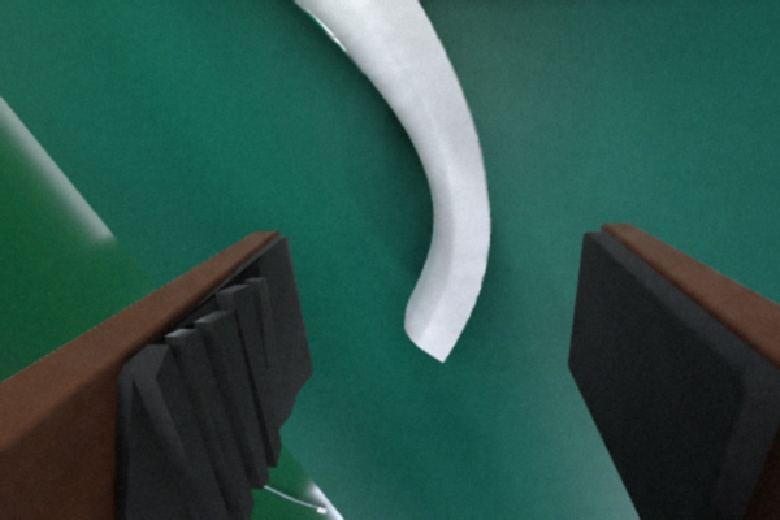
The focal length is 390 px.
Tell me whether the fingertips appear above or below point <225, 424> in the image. Above.
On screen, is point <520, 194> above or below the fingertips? Above.
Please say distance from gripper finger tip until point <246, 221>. Approximately 10.6 centimetres.
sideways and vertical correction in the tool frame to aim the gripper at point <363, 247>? Left 2.8 centimetres and down 1.9 centimetres.
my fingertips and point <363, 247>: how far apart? Approximately 8.4 centimetres.
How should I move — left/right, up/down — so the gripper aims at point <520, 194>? Right 2.8 centimetres and up 0.2 centimetres.
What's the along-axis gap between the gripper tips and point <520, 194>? Approximately 7.7 centimetres.
